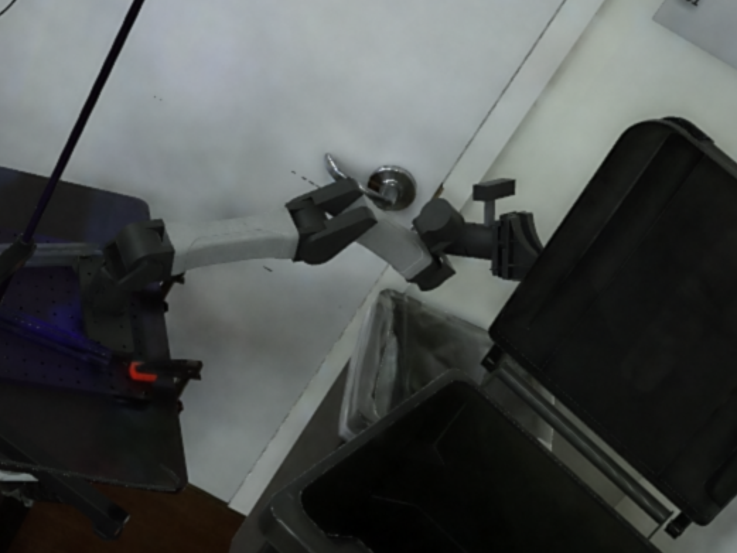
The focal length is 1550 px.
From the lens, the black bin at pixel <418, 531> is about 264 centimeters away.
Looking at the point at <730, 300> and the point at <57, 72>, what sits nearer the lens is the point at <730, 300>.
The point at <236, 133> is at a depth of 275 centimeters.
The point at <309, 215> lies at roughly 233 centimeters from the camera.
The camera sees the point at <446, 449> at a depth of 256 centimeters.
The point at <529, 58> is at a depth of 256 centimeters.
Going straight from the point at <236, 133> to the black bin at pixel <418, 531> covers 77 centimeters.
